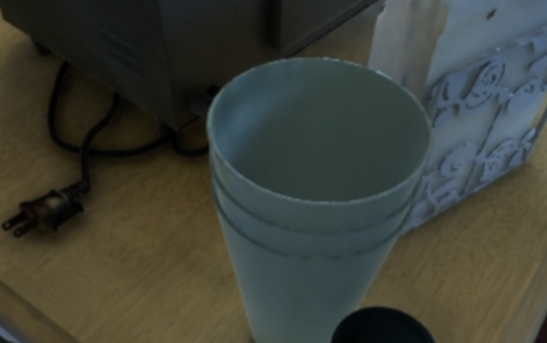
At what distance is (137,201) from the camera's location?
0.409 metres

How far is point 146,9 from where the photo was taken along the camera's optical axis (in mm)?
373

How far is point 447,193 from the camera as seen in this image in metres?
0.401

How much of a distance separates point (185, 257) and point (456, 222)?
0.646 feet

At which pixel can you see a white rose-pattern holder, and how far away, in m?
(459, 160), 0.375 m

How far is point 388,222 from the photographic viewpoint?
0.213 m

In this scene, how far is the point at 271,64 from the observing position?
0.833ft

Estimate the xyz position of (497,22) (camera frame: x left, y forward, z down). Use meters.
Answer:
(-0.118, 0.302, -0.077)

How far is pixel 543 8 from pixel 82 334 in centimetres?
32.7

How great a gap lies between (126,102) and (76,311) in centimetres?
21.0

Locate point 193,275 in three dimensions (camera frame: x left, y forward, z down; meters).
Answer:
(0.053, 0.363, 0.069)

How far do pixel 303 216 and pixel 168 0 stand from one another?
22.2cm

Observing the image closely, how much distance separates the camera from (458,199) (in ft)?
1.363

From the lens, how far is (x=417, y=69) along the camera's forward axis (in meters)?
0.297

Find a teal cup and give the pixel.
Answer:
(315,160)

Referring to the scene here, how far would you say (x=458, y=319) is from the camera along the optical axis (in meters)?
0.345
